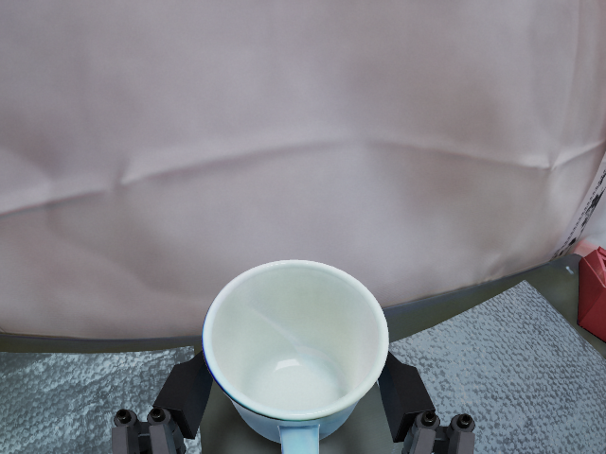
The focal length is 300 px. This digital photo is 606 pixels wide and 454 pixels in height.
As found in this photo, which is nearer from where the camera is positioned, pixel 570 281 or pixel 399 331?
pixel 399 331

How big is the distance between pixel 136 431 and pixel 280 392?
118 mm

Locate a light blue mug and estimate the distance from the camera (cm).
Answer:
[285, 351], 20.0 cm

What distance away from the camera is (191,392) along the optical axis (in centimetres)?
9.9

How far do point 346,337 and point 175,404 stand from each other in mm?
103

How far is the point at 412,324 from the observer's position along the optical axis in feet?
0.890

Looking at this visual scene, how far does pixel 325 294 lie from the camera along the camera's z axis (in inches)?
6.15

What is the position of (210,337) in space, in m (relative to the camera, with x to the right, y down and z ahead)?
(-0.039, 0.047, 0.115)

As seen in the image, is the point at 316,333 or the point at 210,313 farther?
the point at 316,333

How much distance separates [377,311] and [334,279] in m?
0.029

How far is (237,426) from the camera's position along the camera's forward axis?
18.8cm

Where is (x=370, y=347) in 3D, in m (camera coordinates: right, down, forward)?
(0.031, 0.056, 0.127)

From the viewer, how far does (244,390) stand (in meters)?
0.172

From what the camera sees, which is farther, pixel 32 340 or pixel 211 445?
pixel 32 340

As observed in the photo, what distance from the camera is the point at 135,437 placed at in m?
0.072

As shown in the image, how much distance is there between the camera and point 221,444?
0.573 feet

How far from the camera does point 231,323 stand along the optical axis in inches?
5.61

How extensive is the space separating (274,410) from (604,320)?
0.410m
